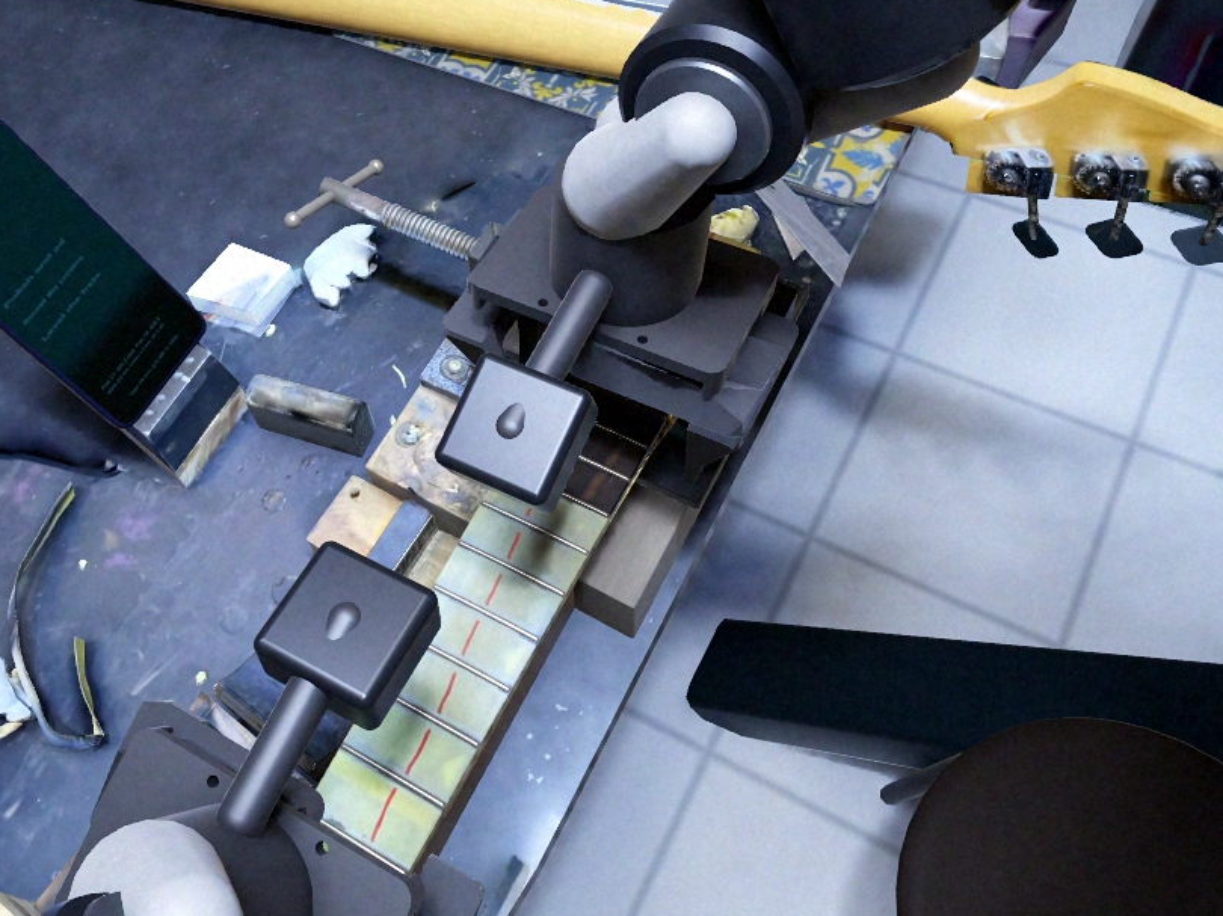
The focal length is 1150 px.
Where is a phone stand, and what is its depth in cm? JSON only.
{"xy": [192, 435], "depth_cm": 61.0}
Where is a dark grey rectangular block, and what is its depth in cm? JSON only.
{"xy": [352, 423], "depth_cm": 59.5}
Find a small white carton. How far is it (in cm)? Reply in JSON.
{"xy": [231, 290], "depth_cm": 66.9}
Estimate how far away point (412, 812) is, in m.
0.43
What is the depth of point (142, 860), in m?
0.26
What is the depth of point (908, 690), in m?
1.14
